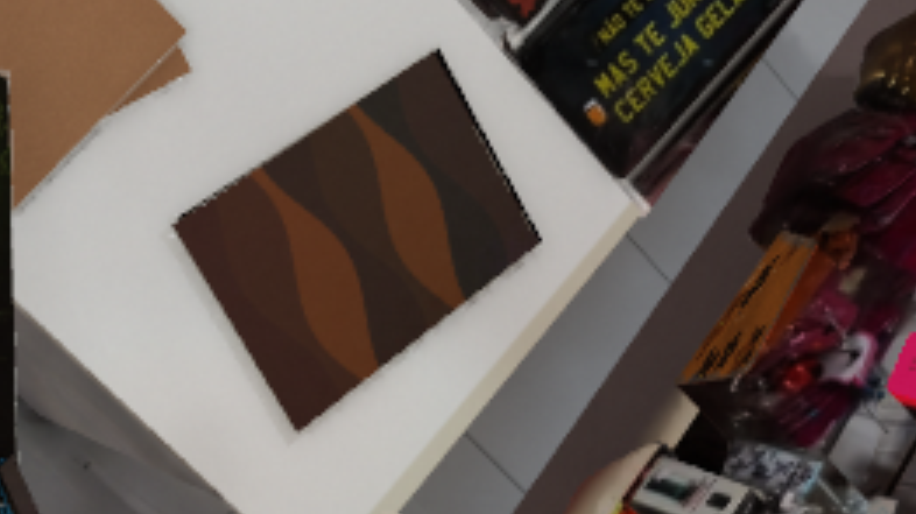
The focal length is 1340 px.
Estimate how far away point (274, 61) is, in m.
1.13
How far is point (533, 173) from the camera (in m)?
1.24
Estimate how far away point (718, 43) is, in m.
1.33
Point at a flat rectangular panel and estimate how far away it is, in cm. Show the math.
Pixel: (347, 208)
Endpoints: (290, 146), (422, 340)
Size in pixels = sqrt((422 - 290)^2 + (340 - 146)^2) = 235 px
Physical size: about 20.7 cm
Distance from the camera = focal length * physical size / size in pixels = 1340 * 20.7 / 235 = 118.0 cm
